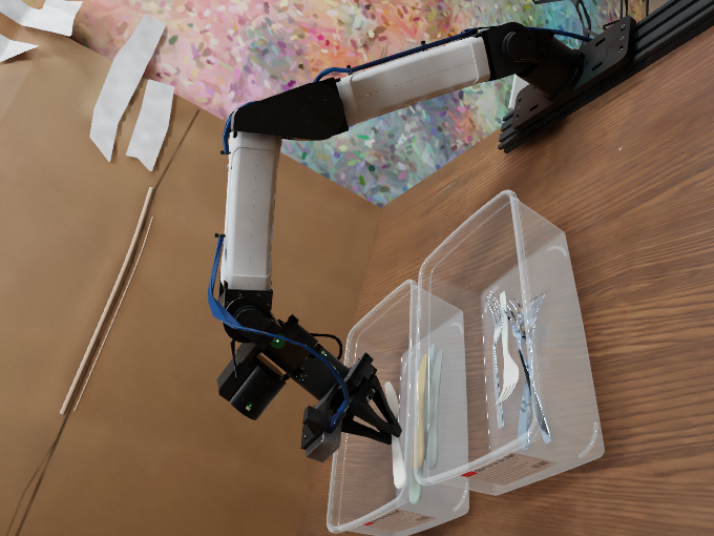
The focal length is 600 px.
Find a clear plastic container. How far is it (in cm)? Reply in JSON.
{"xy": [566, 390], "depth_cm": 56.3}
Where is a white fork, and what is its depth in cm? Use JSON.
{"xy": [511, 373], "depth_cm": 71.3}
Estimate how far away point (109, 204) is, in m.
1.03
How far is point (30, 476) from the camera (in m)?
0.89
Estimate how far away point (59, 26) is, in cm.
103.3
